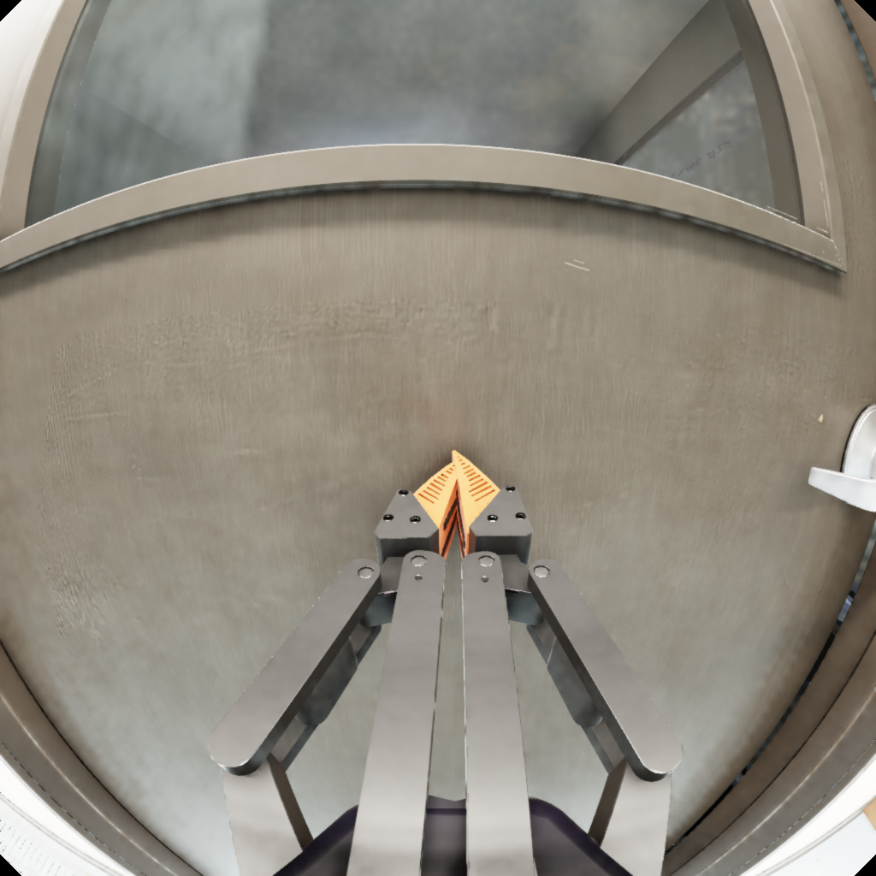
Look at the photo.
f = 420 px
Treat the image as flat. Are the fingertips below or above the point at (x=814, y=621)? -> above
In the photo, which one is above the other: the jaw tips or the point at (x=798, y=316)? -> the point at (x=798, y=316)
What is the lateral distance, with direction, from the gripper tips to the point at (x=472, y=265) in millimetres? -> right by 7 mm
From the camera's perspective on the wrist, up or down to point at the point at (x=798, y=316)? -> up
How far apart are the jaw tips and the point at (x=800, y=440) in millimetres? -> 248 mm
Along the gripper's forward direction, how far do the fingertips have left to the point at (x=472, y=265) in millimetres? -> 27 mm
